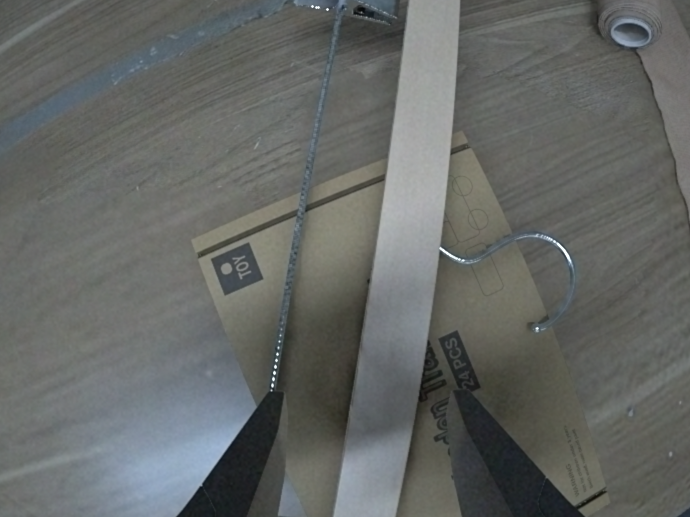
Prompt: How much farther into the scene does the arm wrap at (631, 20) lie than the wooden trouser hanger at (430, 139)?
Response: about 0.057 metres

Prompt: does pixel (508, 214) exceed 0.2 metres in distance from the camera
Response: yes

Prompt: What distance separates the arm wrap at (631, 20) from pixel (508, 214)?
Response: about 0.181 metres

Prompt: What's the depth of pixel (57, 175) in this frame?
Response: about 0.287 metres

Prompt: Need the farther of pixel (35, 330) and pixel (556, 387) from the camera.
Response: pixel (35, 330)

Prompt: how far between the wooden trouser hanger at (430, 139) and pixel (314, 469)
Response: about 0.162 metres

